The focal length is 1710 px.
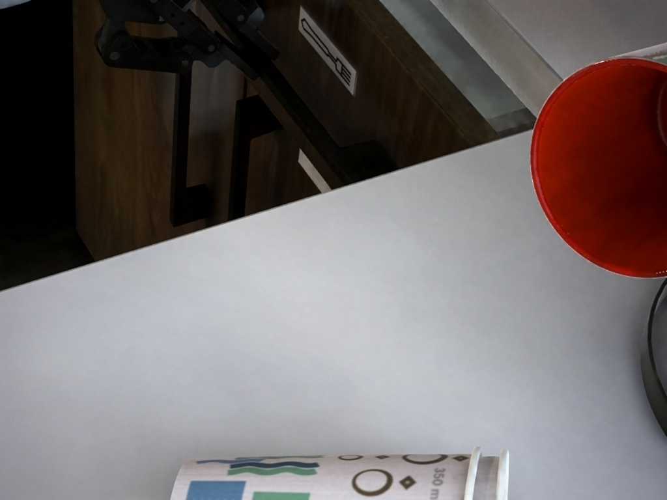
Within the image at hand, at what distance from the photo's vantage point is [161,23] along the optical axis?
1077 millimetres

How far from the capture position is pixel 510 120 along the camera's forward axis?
1.014 metres

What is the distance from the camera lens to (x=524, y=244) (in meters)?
0.849

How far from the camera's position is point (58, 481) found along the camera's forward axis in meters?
0.720

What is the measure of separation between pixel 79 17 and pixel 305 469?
3.593ft

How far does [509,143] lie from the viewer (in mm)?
903

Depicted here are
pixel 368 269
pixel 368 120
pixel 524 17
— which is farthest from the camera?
pixel 368 120

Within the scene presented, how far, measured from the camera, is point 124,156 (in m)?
1.672

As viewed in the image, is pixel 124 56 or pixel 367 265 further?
pixel 124 56

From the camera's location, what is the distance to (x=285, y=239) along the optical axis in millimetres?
836

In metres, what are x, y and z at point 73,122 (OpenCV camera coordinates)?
(-0.298, -0.147, 1.963)

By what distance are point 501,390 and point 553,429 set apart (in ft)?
0.099

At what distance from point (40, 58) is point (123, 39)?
2.734 ft

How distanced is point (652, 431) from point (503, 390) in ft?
0.226

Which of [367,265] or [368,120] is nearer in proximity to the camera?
[367,265]

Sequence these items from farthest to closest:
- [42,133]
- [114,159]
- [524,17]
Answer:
[42,133] > [114,159] > [524,17]

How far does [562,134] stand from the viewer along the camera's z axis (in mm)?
704

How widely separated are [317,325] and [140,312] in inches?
3.24

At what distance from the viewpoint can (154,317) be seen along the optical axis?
79.1 centimetres

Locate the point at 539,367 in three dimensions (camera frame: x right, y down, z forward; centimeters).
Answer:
(9.5, 5.4, 79.2)

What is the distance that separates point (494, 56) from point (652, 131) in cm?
24.5

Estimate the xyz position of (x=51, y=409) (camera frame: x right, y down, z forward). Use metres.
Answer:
(-0.123, 0.069, 0.747)

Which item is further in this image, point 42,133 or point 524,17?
point 42,133
